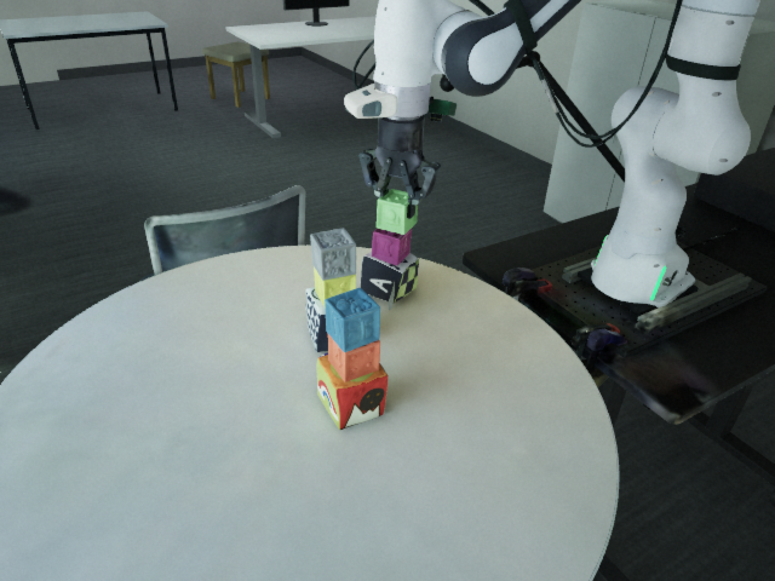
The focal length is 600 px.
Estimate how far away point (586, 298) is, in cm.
124.5
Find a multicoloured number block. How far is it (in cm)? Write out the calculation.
Pixel: (355, 401)
Edge pixels: (317, 390), (386, 395)
Size in pixels = √((386 − 317)² + (395 − 390)²) = 69 px
True size ≈ 10.4 cm
Depth = focal length × true size ÷ size in pixels = 600 × 10.4 ÷ 69 = 90.4 cm
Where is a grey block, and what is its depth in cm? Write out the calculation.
Pixel: (331, 253)
Edge pixels: (329, 230), (338, 277)
Size in pixels = √((338 − 329)² + (277 − 230)²) = 48 px
True size ≈ 7.5 cm
Depth = focal length × true size ÷ size in pixels = 600 × 7.5 ÷ 48 = 93.8 cm
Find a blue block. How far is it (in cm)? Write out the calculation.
Pixel: (346, 328)
Edge pixels: (344, 293), (361, 345)
Size in pixels = √((361 − 344)² + (345 − 293)²) = 55 px
True size ≈ 7.4 cm
Depth = focal length × true size ÷ size in pixels = 600 × 7.4 ÷ 55 = 80.7 cm
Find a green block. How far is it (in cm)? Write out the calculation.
Pixel: (395, 202)
Edge pixels: (394, 232), (400, 190)
Size in pixels = √((400 − 394)² + (232 − 190)²) = 42 px
True size ≈ 7.7 cm
Depth = focal length × true size ÷ size in pixels = 600 × 7.7 ÷ 42 = 110.0 cm
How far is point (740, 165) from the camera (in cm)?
168.3
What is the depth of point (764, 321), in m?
1.218
